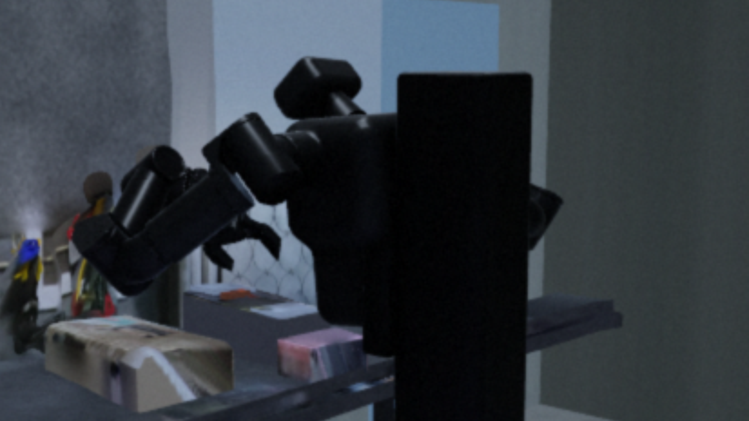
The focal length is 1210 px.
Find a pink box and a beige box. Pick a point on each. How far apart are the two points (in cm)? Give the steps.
Pink box: pixel (292, 367), depth ≈ 242.4 cm
Beige box: pixel (100, 352), depth ≈ 229.4 cm
Gap across the image ≈ 36.7 cm
Depth gap = 242.4 − 229.4 = 13.0 cm
Straight-line distance = √(gap across the image² + depth gap²) = √(36.7² + 13.0²) = 38.9 cm
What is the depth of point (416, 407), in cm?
203.0
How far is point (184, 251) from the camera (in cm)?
199.8
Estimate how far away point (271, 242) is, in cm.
238.6
